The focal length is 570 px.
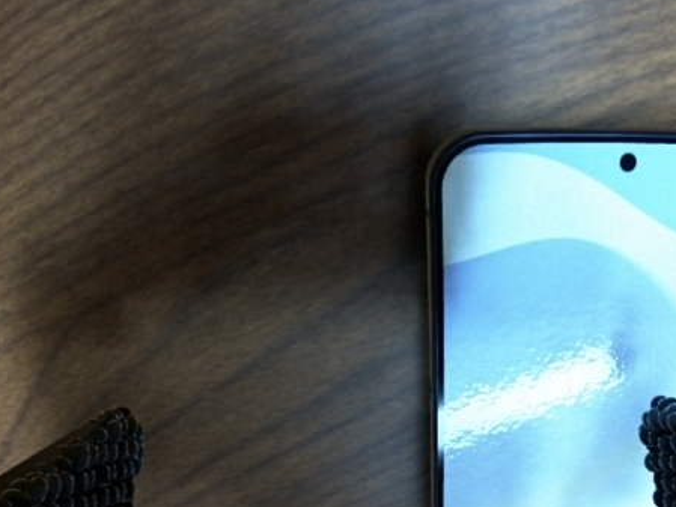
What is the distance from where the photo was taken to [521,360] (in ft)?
0.35

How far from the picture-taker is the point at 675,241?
0.10 m

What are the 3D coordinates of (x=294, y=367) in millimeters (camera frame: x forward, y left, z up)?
(121, 10, -25)

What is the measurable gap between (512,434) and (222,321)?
67 mm

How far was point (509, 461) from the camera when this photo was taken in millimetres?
116

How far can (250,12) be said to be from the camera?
0.10m

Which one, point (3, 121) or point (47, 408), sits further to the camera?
point (47, 408)

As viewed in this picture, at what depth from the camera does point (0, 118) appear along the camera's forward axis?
0.10 metres

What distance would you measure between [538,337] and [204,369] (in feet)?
0.23

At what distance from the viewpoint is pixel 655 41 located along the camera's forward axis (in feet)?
0.31

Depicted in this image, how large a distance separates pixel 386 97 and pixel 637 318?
68 mm

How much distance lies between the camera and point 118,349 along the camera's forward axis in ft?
0.40

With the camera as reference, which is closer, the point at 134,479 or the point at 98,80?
the point at 98,80

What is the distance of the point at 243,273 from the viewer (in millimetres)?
114

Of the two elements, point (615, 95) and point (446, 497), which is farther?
point (446, 497)

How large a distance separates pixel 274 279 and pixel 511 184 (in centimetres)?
5.0

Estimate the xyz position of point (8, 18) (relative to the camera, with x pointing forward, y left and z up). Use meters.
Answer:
(0.098, 0.070, 0.049)
